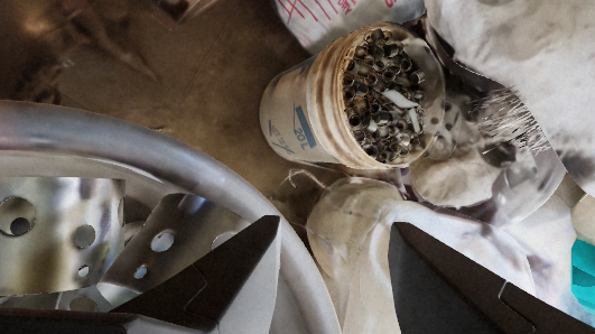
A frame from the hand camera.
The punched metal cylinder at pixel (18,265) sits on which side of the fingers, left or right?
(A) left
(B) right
(A) left
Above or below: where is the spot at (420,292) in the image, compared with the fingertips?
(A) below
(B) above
(A) below
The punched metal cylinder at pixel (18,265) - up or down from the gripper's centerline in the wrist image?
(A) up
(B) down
(B) down
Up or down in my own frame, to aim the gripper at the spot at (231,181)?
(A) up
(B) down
(B) down
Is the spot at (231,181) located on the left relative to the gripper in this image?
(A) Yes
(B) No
(A) Yes
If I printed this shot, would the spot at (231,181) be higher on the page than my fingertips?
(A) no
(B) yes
(B) yes
